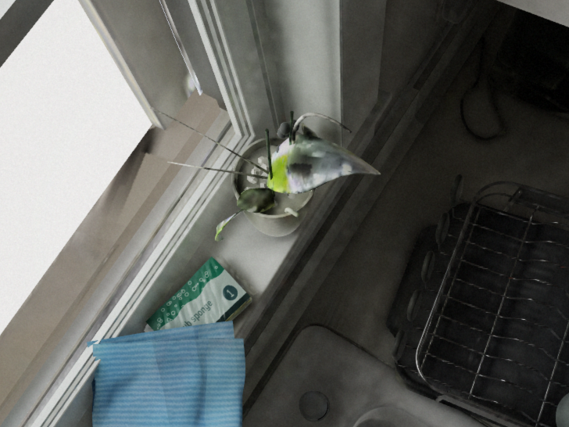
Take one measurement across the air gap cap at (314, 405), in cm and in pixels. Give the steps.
Actual span ≈ 4.4 cm
Edges: (303, 417), (325, 395)
Apparent span = √((325 − 303)² + (417 − 395)²) = 31 px
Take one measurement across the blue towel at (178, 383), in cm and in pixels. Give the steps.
Actual span ≈ 17.4 cm
Edges: (92, 389), (244, 379)
Apparent span = √((244 − 92)² + (389 − 379)²) = 152 px
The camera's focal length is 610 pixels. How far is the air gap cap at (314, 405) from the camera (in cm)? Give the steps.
Distance = focal length × actual span / apparent span = 610 × 4.4 / 31 = 86.6 cm
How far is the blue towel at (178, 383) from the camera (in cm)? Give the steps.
Distance = focal length × actual span / apparent span = 610 × 17.4 / 152 = 69.8 cm
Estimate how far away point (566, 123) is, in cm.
100.2
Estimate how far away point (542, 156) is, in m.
0.992
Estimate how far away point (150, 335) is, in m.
0.697
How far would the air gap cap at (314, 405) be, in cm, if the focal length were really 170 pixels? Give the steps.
Distance = focal length × actual span / apparent span = 170 × 4.4 / 31 = 24.1 cm
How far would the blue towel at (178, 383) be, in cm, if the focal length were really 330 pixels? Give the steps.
Distance = focal length × actual span / apparent span = 330 × 17.4 / 152 = 37.8 cm
